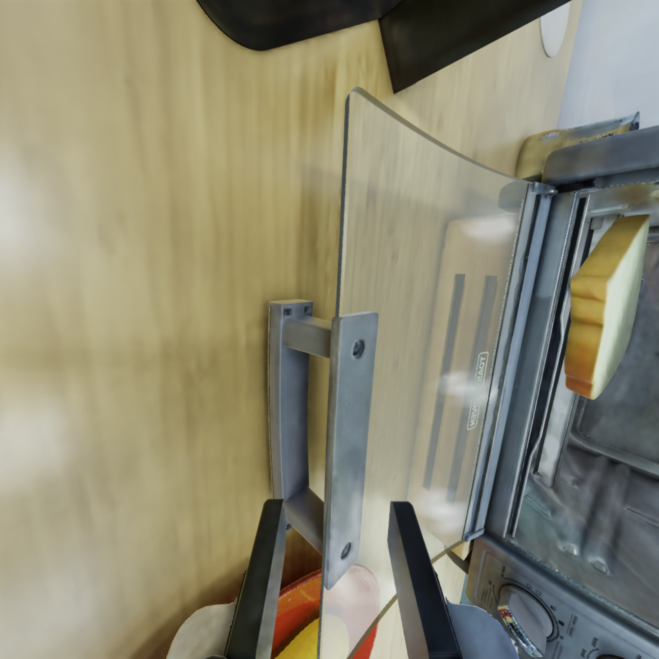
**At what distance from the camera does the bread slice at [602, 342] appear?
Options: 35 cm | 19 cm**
19 cm

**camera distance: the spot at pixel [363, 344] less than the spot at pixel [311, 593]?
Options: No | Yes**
Yes

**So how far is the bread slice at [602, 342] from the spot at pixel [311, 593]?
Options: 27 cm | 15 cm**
27 cm

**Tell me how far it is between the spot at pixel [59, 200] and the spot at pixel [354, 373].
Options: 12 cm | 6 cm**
12 cm

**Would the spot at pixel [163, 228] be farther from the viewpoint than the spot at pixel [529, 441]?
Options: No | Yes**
No

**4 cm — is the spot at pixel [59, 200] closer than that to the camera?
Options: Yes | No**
No

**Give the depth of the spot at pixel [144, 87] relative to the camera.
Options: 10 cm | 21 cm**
10 cm

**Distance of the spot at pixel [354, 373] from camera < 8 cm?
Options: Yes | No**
No

